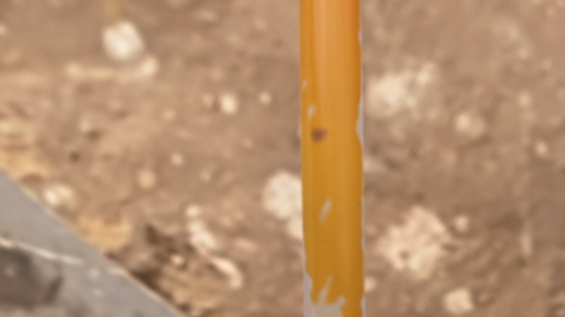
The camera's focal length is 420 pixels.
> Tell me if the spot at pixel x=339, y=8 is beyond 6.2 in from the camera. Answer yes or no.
no
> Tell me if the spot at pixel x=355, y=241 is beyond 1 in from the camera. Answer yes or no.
yes
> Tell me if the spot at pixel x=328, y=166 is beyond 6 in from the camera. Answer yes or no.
no
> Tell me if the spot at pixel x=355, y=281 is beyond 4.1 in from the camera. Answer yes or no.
no
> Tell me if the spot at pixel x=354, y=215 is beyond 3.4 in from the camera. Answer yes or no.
no
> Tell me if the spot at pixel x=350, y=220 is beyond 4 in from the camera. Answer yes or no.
no
